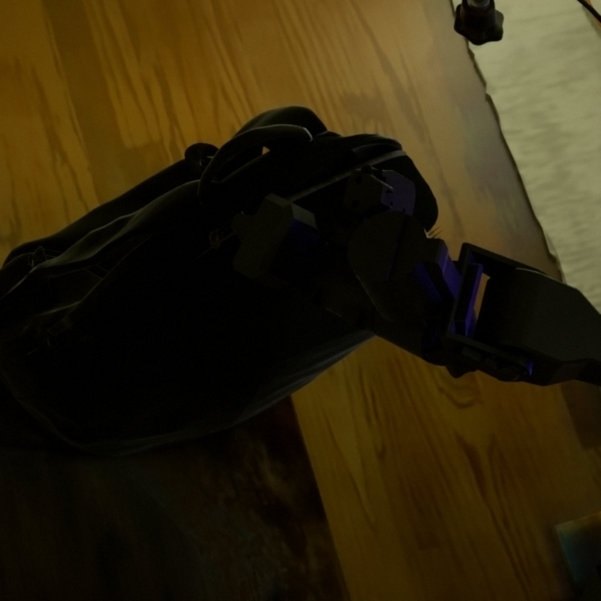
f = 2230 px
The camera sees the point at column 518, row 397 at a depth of 2.92 m.
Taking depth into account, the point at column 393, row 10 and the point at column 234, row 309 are 1.43 m apart.
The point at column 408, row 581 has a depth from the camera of 2.81 m.
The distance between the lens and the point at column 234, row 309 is 1.82 m.
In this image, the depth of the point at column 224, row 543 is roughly 2.02 m.
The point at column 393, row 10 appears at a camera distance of 3.18 m.
